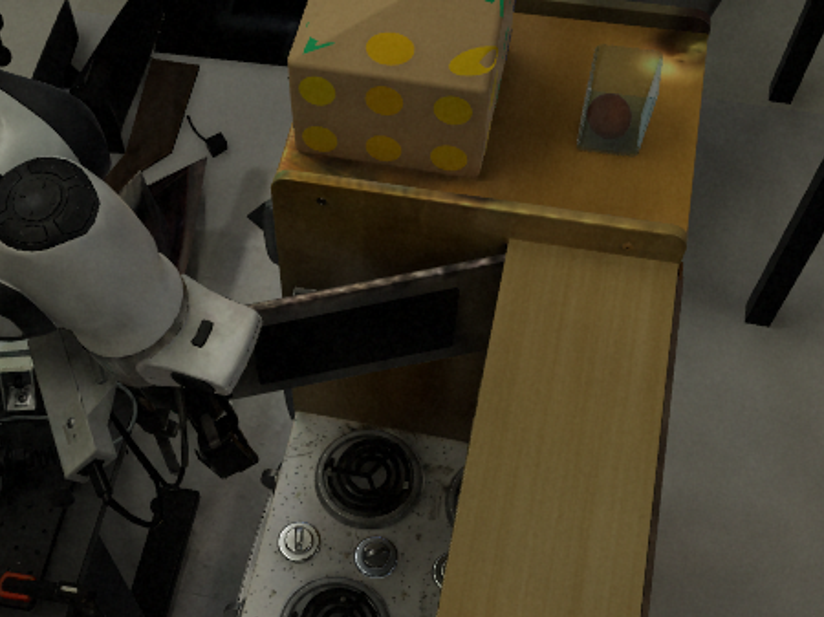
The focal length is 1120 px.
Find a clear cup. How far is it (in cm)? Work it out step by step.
Position in the image: (619, 105)
Edges: (610, 153), (631, 48)
Size in the image = sqrt((631 - 610)^2 + (153 - 48)^2) = 107 px
True size ≈ 9.4 cm
Distance from the camera = focal length * true size / size in the image = 1120 * 9.4 / 107 = 98.4 cm
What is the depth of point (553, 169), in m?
1.06
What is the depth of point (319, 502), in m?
1.40
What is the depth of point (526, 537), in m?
0.91
